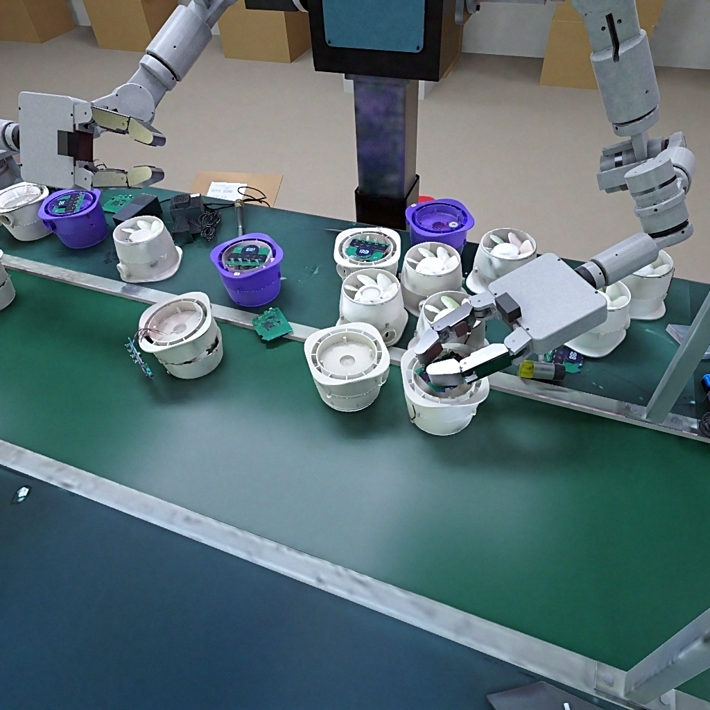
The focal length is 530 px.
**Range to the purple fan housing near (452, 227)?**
About 47.2 inches.

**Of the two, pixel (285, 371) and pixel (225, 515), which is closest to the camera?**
Pixel (225, 515).

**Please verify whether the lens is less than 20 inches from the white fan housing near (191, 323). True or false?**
False.

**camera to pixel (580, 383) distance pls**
About 38.4 inches.

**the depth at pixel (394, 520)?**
About 32.3 inches.

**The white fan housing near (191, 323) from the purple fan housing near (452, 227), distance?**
About 23.8 inches.

